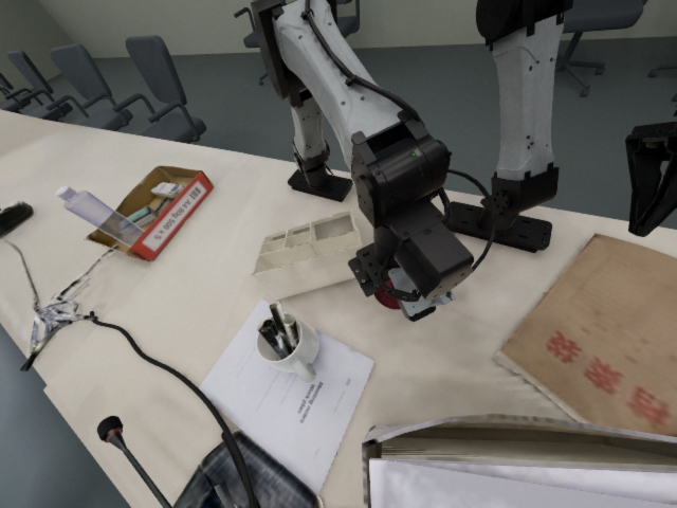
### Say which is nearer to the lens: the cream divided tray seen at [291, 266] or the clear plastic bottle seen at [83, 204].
the cream divided tray

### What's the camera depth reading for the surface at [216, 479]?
37.7 centimetres

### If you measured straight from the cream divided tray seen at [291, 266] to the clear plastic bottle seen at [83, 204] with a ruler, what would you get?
52.9 centimetres

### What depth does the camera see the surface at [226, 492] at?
36.2 centimetres

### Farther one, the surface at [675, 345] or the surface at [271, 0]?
the surface at [675, 345]

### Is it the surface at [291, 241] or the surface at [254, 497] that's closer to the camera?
the surface at [254, 497]

